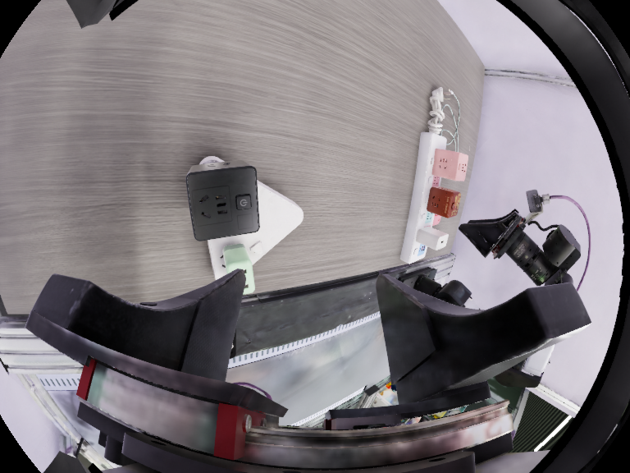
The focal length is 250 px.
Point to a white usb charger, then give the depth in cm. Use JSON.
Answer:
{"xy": [428, 240], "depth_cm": 50.2}

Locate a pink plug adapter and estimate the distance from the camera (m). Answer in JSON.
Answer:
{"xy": [451, 165], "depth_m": 0.442}

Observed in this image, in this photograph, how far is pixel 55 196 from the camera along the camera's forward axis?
157 mm

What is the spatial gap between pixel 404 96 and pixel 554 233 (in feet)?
1.245

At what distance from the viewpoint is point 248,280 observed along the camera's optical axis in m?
0.247

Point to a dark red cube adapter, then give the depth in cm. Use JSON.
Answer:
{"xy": [445, 203], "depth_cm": 47.3}

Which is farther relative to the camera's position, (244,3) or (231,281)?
(244,3)

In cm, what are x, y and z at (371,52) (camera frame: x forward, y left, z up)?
(32.6, -9.3, 30.4)

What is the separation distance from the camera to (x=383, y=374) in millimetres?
839

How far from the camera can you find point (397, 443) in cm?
2.6

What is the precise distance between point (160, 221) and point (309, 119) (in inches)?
9.06

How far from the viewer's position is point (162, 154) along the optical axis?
22.3 centimetres

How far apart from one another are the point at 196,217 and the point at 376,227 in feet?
1.187

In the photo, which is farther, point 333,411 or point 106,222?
point 106,222

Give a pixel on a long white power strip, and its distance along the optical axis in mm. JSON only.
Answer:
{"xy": [419, 206], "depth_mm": 504}

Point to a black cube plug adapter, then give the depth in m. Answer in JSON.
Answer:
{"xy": [215, 209], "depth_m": 0.194}

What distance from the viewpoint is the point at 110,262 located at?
219 millimetres

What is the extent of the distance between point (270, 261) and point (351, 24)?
0.392 m

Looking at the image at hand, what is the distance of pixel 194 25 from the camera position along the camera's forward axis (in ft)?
0.595

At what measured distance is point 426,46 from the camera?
39.6 centimetres

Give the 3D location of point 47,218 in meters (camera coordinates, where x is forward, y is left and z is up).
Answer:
(0.156, 0.287, 0.020)

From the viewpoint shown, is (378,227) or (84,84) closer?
(84,84)
